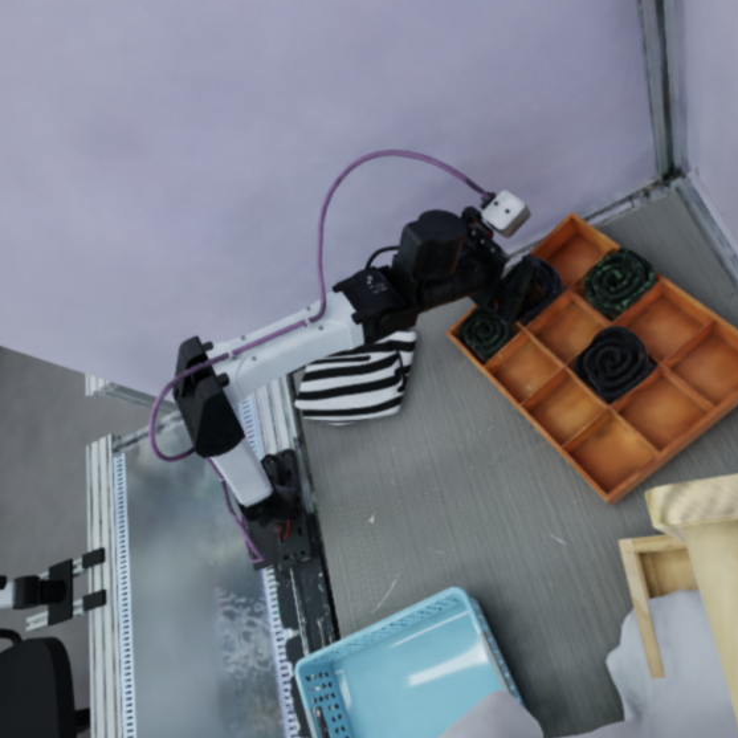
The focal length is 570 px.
1. Identify the one closer to the camera: the brown wooden compartment box at <610, 441> or the surface at <194, 538>.
the brown wooden compartment box at <610, 441>
2. How far away from the viewer does the dark green rolled cloth at <615, 280> sit in centimetres? A rough figure will do. Write numbers in words.
eighty-four centimetres
3. What's the camera depth reading for the surface at <293, 730> in centimetres? A rough figure will do. Write numbers in words.
ninety centimetres
4. Is the camera more than 200 centimetres away from the light blue plastic basket at <419, 657>? Reply YES or NO.
NO
5. Please report the distance between the lens and the surface at <558, 319>. (Unit: centimetres) A rough figure will do. Write numbers in words.
ninety centimetres
6. Find the depth of the surface at <680, 301>. (Unit: centimetres) A rough figure will do. Write numbers in words.
eighty centimetres
